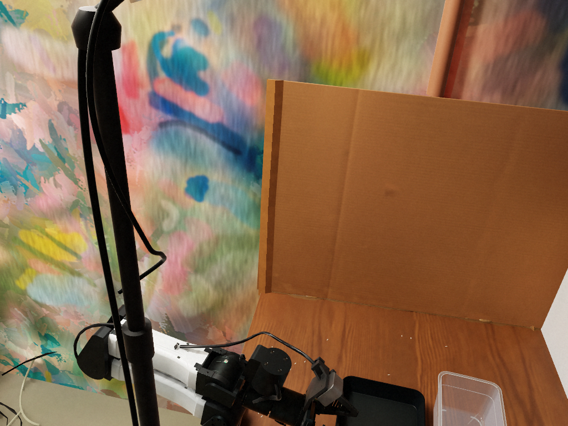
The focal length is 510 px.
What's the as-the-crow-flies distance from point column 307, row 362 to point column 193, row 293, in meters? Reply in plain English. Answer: Straight-line distance, point column 307, row 362 to point column 193, row 293: 0.55m.
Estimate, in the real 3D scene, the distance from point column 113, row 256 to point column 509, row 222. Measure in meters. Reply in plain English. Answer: The straight-line distance between point column 113, row 256 and point column 509, row 222 is 1.18m.
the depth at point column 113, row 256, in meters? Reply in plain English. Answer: Point column 113, row 256 appears at a camera distance of 1.66m.
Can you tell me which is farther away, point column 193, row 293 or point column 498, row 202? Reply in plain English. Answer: Comparing point column 498, row 202 and point column 193, row 293, the more distant object is point column 193, row 293.
